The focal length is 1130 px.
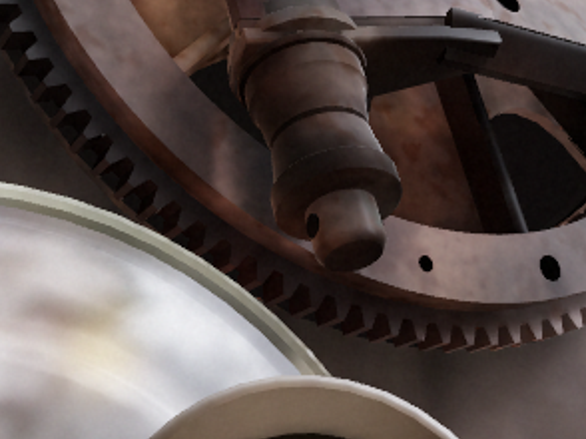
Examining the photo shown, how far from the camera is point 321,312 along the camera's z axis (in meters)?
0.34

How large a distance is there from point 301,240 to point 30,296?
0.542 feet

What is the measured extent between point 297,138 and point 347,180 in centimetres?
1.8

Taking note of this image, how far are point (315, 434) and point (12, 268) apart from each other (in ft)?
0.30

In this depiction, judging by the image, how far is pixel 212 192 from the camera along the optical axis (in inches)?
12.31

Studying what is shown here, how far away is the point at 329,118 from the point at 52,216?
0.14 m

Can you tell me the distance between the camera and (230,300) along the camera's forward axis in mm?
174

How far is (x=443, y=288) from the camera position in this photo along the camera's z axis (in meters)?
0.34

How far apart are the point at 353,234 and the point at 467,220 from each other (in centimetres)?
10.4

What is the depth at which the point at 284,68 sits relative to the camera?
0.30 m

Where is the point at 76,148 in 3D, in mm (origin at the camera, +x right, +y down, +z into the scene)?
(-61, -20, 315)

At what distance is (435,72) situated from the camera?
33.8 centimetres

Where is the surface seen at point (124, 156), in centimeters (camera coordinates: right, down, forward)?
(-4.7, -1.7, 31.2)

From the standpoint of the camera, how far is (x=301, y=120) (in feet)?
0.98

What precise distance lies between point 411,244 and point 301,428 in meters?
0.26

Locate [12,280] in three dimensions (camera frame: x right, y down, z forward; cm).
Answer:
(-4.0, 0.9, 15.8)

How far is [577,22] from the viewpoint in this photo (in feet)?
1.19

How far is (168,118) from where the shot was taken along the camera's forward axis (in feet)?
1.02

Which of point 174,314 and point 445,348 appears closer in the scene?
point 174,314
